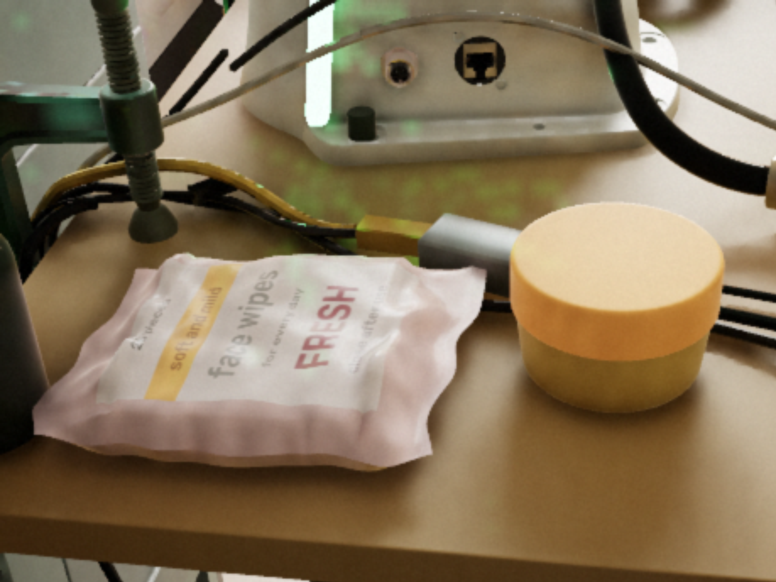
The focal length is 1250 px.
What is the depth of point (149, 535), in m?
0.388
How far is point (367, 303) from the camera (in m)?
0.438
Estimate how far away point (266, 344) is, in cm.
42.2
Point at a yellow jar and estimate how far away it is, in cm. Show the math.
Pixel: (592, 393)
Endpoints: (524, 365), (697, 374)
Apparent span = √((697 - 524)² + (374 - 365)²) = 173 px
Physical span ≈ 5.8 cm
Distance from the camera = focal length · physical span / apparent span = 1250 · 5.8 / 173 = 41.9 cm
